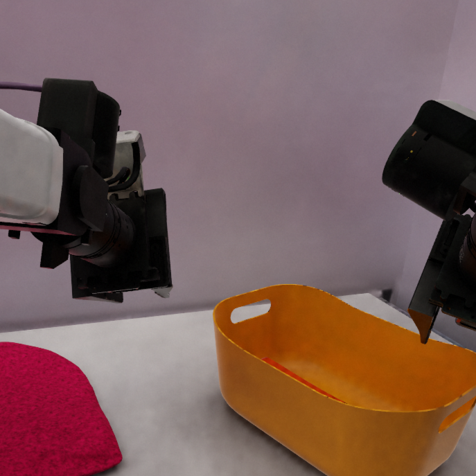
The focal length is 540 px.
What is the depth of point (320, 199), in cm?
98.2
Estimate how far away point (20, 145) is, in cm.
27.9
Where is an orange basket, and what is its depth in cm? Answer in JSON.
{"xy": [389, 380], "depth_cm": 70.6}
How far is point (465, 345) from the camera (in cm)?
99.5
